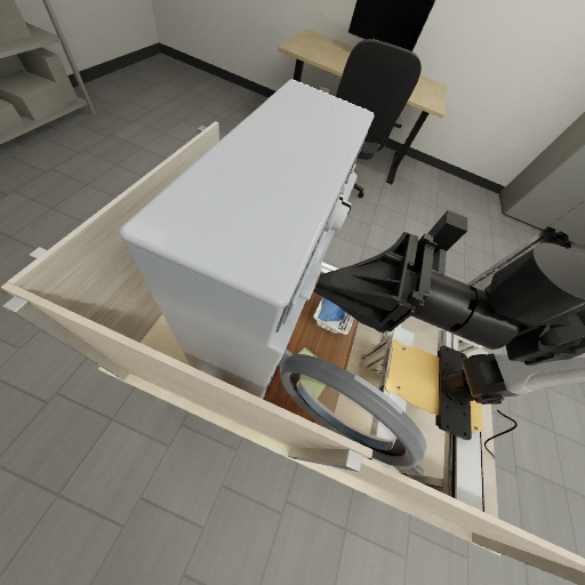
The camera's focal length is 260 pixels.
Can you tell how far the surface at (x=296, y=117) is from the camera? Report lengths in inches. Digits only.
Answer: 13.3
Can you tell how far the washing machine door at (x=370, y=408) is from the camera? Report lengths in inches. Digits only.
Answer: 12.2
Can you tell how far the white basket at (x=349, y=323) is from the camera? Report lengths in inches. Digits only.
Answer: 27.0
